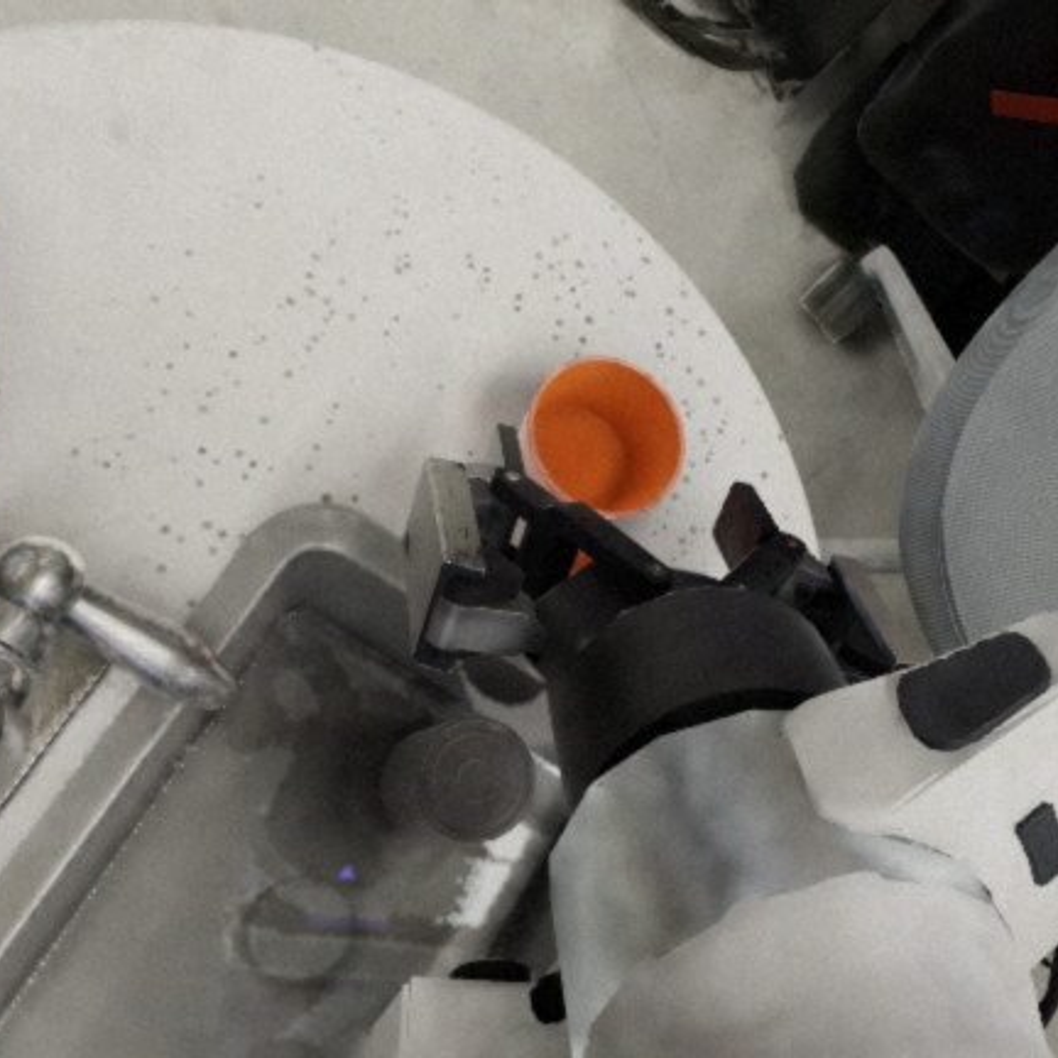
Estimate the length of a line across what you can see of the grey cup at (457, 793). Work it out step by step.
Real size: about 4.1 cm
Opposite edges: (457, 720), (457, 841)
Apparent size = 841 - 720 = 121 px
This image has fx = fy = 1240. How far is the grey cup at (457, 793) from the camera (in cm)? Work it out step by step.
Depth = focal length * real size / apparent size = 1240 * 4.1 / 121 = 42.0 cm
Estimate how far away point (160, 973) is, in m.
0.432
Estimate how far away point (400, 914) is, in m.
0.470
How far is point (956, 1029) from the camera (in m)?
0.194
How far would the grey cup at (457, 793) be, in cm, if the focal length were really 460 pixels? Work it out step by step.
Depth = focal length * real size / apparent size = 460 * 4.1 / 121 = 15.6 cm
